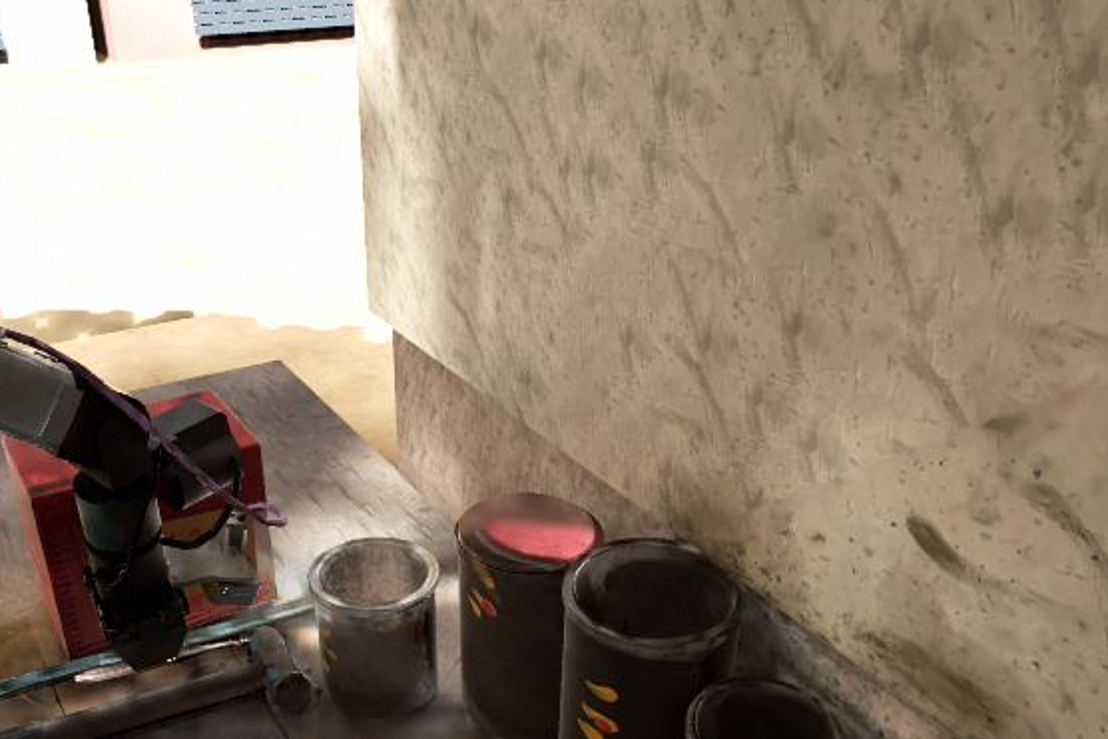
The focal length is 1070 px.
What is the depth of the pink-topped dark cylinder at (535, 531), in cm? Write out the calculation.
True size ≈ 10.3 cm
Endpoints: (458, 531), (595, 531)
Apparent size = 595 - 458 = 137 px
Depth = focal length · true size / apparent size = 1070 · 10.3 / 137 = 80.4 cm
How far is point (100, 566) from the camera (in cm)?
82.1
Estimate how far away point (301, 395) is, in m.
1.41
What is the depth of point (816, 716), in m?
0.69
